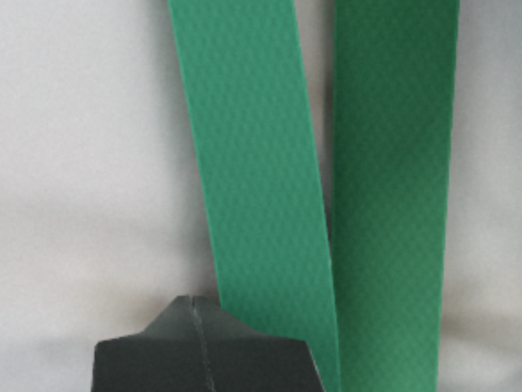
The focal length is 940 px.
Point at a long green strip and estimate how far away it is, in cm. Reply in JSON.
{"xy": [259, 232], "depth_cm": 13.0}
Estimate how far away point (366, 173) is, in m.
0.133
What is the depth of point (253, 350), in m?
0.107
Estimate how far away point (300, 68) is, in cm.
12.2
